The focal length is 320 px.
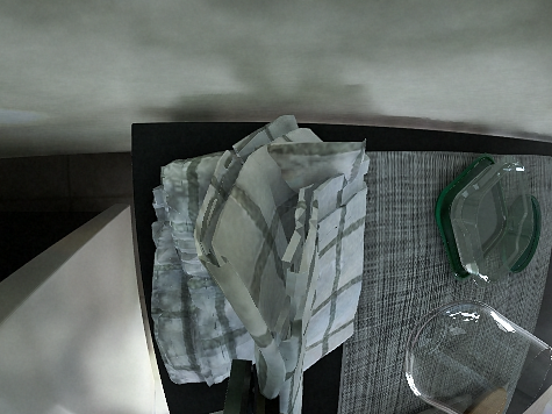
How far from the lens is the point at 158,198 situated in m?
0.15

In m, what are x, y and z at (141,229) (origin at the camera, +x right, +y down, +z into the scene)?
(-0.075, 0.014, 0.167)

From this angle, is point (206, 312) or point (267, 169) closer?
point (267, 169)

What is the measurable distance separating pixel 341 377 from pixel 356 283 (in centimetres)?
10.3

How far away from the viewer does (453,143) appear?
0.23 metres

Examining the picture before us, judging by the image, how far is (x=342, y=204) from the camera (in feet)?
0.47

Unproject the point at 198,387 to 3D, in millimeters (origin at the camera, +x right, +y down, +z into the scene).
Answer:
(-52, 124, 190)

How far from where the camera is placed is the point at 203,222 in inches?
3.39

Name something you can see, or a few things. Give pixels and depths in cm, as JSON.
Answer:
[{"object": "white checked towel", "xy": [280, 186], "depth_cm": 12.7}, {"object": "clear glass", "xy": [510, 364], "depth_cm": 14.1}, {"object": "clear container", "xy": [492, 230], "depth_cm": 24.6}]

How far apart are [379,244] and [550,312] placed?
15.78 inches

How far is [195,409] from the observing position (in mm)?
192

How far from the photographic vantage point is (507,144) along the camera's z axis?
0.25m

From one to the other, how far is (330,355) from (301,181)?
0.499 feet

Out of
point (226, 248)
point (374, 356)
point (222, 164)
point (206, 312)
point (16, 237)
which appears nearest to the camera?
point (226, 248)

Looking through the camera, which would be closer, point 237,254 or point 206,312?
point 237,254

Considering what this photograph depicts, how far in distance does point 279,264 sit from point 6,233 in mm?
647

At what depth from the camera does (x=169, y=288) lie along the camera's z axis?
15.3cm

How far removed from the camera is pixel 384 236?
0.706 feet
